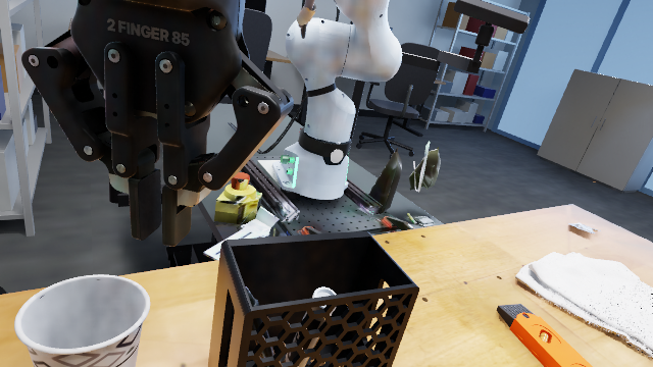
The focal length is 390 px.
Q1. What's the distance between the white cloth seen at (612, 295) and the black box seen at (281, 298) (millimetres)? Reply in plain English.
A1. Approximately 532mm.

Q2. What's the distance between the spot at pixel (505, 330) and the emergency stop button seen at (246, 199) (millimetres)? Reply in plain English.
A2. Approximately 540mm.

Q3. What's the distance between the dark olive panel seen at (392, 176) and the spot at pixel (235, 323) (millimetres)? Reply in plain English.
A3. Approximately 740mm.

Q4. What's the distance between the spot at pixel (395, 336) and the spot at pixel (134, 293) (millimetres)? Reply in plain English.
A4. Approximately 204mm.

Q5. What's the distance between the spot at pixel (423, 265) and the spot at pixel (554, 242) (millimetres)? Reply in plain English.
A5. Approximately 339mm.

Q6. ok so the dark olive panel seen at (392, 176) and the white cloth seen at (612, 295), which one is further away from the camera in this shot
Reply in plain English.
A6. The dark olive panel, I'd say.

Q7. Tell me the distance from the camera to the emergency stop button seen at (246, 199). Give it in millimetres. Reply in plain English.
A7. Around 818mm.

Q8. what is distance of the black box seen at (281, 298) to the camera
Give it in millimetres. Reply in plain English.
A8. Close to 332mm.

